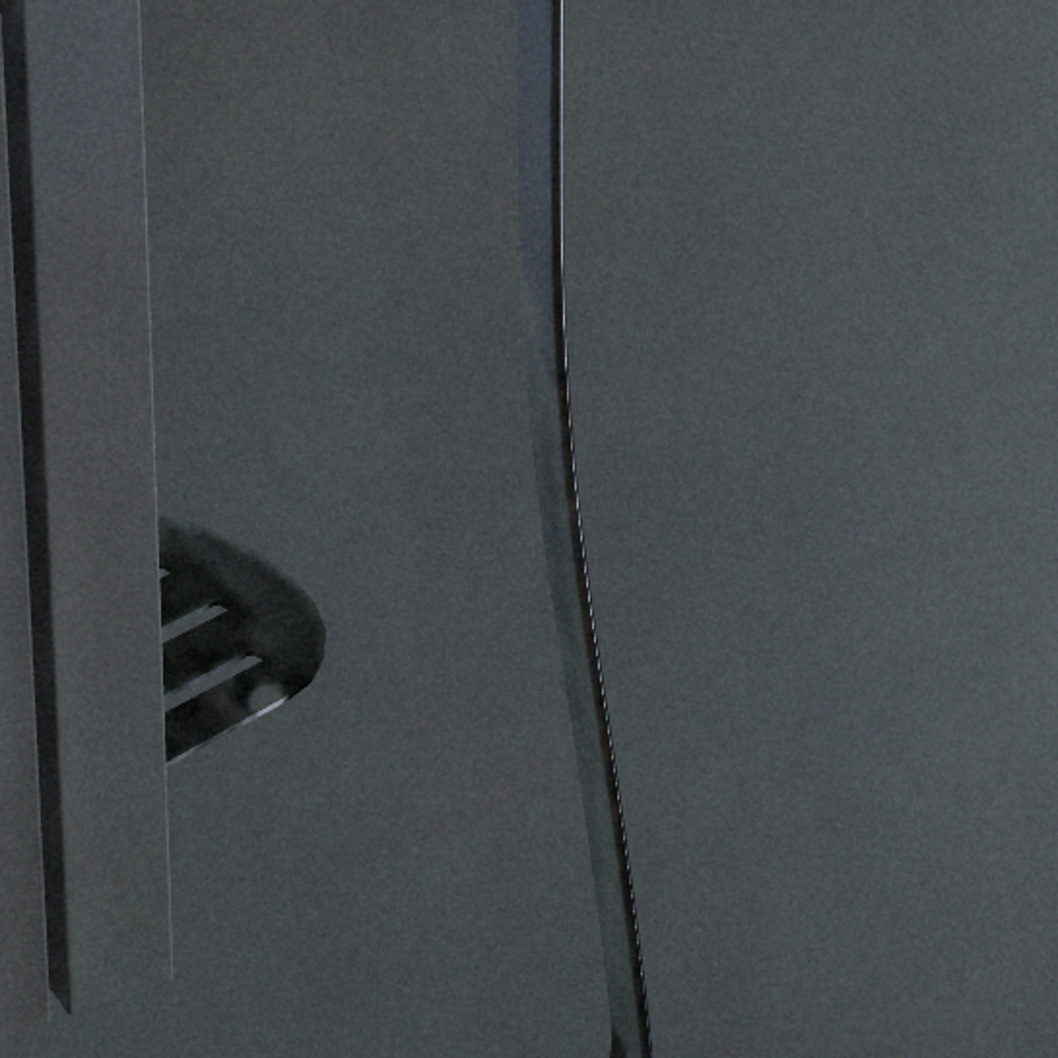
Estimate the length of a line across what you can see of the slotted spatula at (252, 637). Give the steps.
Physical span ≈ 3.0 cm
Endpoints: (171, 640), (325, 635)
Apparent span = √((325 - 171)² + (640 - 635)²) = 154 px
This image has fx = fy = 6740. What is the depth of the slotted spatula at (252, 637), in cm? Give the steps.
Depth = focal length · physical span / apparent span = 6740 · 3.0 / 154 = 131.3 cm
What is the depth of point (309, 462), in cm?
147.0
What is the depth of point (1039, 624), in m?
1.617
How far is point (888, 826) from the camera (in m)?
1.630
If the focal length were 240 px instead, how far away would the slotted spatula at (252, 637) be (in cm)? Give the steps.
Depth = focal length · physical span / apparent span = 240 · 3.0 / 154 = 4.7 cm
